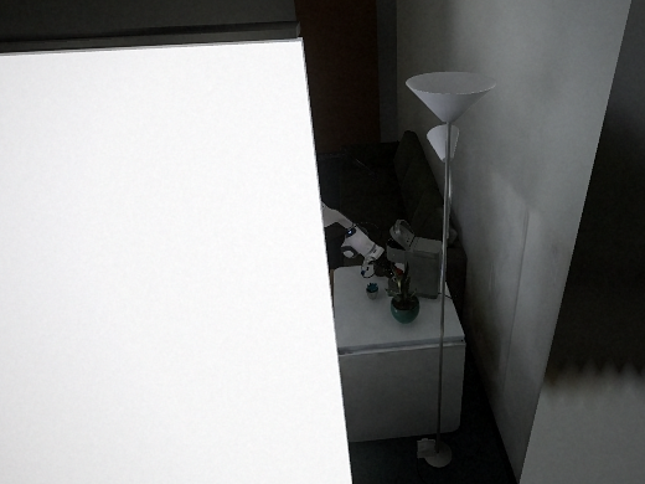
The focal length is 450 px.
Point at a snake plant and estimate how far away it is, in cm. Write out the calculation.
Pixel: (408, 313)
Opposite edges: (395, 269), (409, 323)
Size in pixels = √((409 - 395)² + (323 - 269)²) = 56 px
True size ≈ 27.1 cm
Depth = focal length × true size / size in pixels = 450 × 27.1 / 56 = 217.8 cm
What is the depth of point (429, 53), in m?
3.37
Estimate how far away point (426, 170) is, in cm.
340.9
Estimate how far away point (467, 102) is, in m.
1.33
